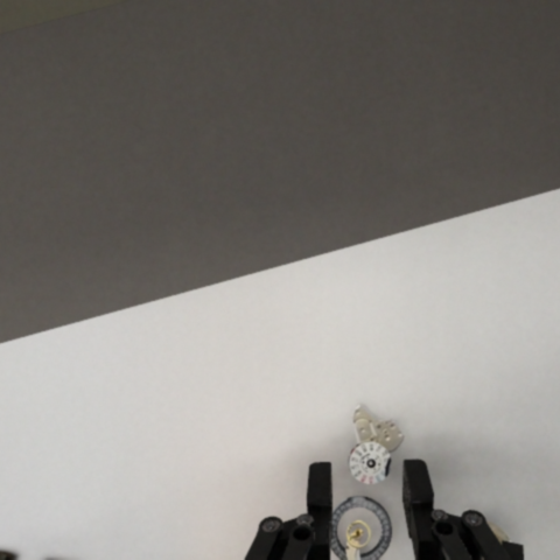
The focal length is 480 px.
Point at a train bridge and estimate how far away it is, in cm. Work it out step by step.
Pixel: (389, 434)
Edges: (353, 421), (401, 444)
Span in pixels = √((401 − 353)² + (444 − 421)²) = 53 px
Physical span ≈ 2.1 cm
Depth = focal length × physical span / span in pixels = 480 × 2.1 / 53 = 19.0 cm
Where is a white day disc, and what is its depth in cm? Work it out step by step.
Pixel: (364, 455)
Edges: (349, 455), (390, 469)
Span in pixels = √((390 − 349)² + (469 − 455)²) = 43 px
Physical span ≈ 1.7 cm
Depth = focal length × physical span / span in pixels = 480 × 1.7 / 43 = 19.0 cm
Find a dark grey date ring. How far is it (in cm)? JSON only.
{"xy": [386, 527], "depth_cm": 18.9}
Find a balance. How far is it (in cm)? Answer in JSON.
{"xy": [354, 538], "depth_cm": 18.7}
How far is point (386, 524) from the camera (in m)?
0.189
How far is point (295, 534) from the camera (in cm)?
14.4
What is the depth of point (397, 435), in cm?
19.3
